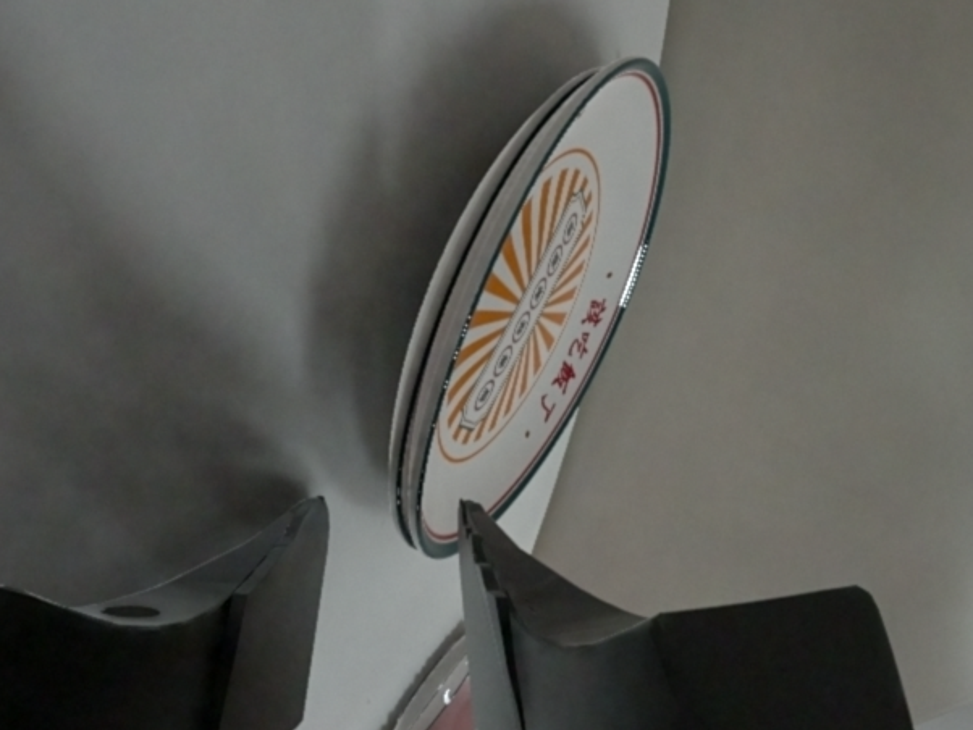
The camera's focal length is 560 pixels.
From the end effector fingertips to the white plate located at (553, 210) it is 96 millimetres.
Depth-wise, along the approach, the point at (582, 451) lies in front of the fingers by 242 millimetres.
Taken left-right from the claw, the point at (810, 4) is located 189 millimetres right.
Along the gripper's pointing direction, the point at (810, 4) lies ahead of the fingertips by 185 millimetres.
Along the gripper's pointing direction, the point at (970, 278) lies ahead of the fingertips by 113 millimetres.
